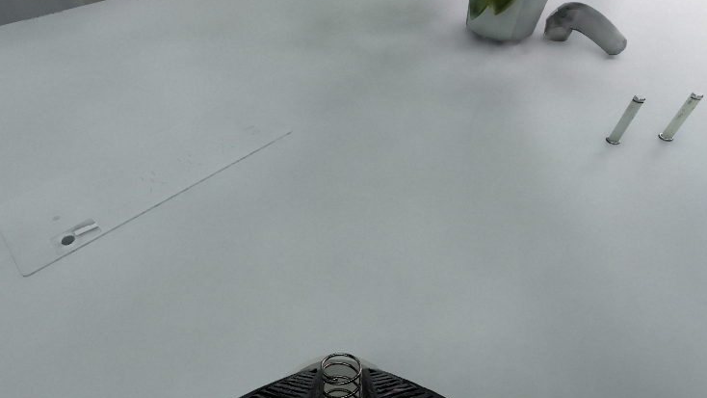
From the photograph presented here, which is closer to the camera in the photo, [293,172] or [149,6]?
[293,172]

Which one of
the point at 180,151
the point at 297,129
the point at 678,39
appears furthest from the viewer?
the point at 678,39

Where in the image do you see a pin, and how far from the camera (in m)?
(625, 118), 0.418 m

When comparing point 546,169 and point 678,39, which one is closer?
point 546,169

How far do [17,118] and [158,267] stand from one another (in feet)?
1.107

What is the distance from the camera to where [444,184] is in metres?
0.389

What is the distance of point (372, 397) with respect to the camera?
0.363 feet

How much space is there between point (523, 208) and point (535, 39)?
16.31 inches

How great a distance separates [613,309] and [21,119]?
0.664 m

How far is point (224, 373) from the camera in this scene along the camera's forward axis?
0.254 meters

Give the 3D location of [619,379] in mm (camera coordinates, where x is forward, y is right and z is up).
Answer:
(257, 180, -122)

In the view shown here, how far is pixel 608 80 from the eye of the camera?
0.545 metres

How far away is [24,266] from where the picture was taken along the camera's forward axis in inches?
12.18

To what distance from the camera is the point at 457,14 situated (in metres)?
0.716

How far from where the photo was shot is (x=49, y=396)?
242 mm

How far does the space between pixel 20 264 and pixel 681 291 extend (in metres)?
0.543

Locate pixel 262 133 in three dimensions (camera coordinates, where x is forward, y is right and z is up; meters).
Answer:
(0.443, -0.108, 0.078)

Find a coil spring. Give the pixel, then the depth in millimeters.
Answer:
[335, 355], 143 millimeters

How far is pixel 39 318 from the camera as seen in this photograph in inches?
11.01

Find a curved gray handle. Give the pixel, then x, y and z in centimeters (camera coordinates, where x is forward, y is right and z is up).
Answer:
(603, 37), at (58.5, 38.4, 24.9)
